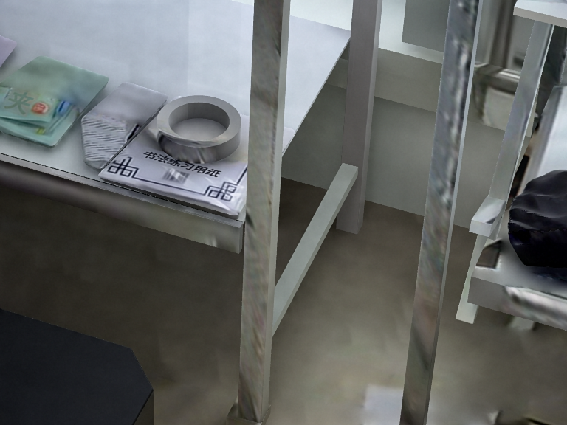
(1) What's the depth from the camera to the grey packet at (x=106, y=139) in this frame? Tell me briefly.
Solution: Maybe 9.4 feet.
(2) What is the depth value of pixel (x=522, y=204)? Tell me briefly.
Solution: It's roughly 8.8 feet from the lens.
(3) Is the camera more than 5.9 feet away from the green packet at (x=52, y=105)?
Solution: yep
